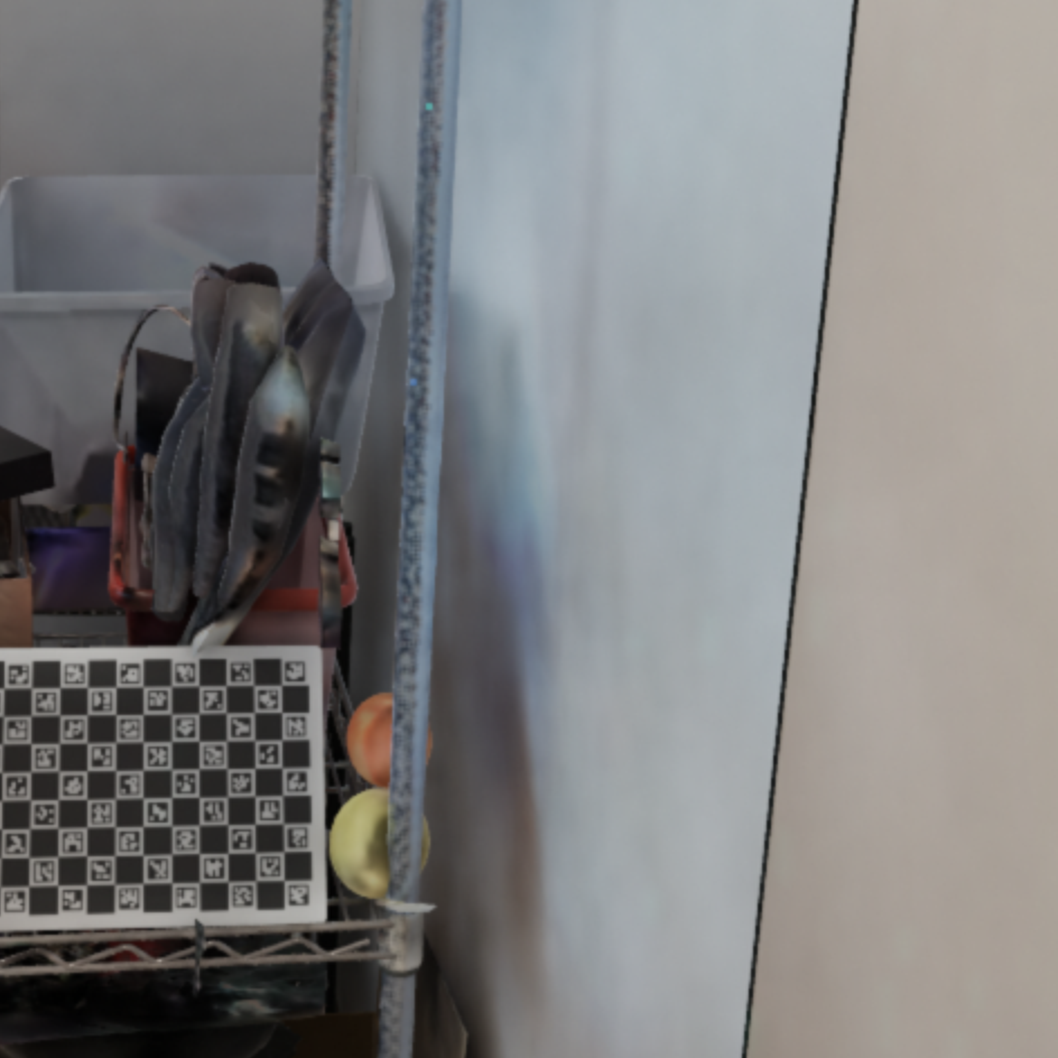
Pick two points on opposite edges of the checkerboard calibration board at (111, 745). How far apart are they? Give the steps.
Physical size ≈ 19.8 cm
Edges: (110, 647), (113, 927)
Apparent size = √((113 − 110)² + (927 − 647)²) = 280 px
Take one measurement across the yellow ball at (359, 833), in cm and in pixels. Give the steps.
Physical size ≈ 7.1 cm
Edges: (359, 793), (359, 894)
Apparent size = 894 − 793 = 101 px
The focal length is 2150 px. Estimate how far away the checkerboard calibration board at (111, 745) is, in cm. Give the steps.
Depth = focal length × physical size ÷ apparent size = 2150 × 19.8 ÷ 280 = 152.0 cm
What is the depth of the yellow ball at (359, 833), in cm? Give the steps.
Depth = focal length × physical size ÷ apparent size = 2150 × 7.1 ÷ 101 = 151.1 cm
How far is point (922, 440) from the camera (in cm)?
87.3
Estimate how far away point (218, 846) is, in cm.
153.7
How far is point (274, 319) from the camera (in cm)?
155.7
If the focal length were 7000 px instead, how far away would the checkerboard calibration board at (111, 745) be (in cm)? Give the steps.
Depth = focal length × physical size ÷ apparent size = 7000 × 19.8 ÷ 280 = 495.0 cm
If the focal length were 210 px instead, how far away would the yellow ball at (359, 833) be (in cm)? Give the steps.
Depth = focal length × physical size ÷ apparent size = 210 × 7.1 ÷ 101 = 14.8 cm
